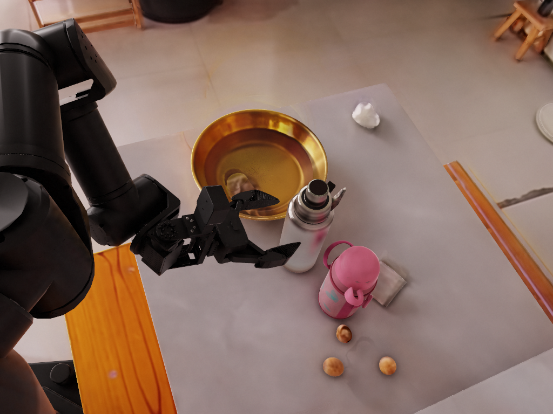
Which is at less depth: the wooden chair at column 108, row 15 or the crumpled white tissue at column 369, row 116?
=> crumpled white tissue
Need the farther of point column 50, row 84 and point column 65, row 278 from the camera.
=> point column 50, row 84
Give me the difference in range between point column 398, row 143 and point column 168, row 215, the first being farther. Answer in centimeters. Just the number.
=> 47.7
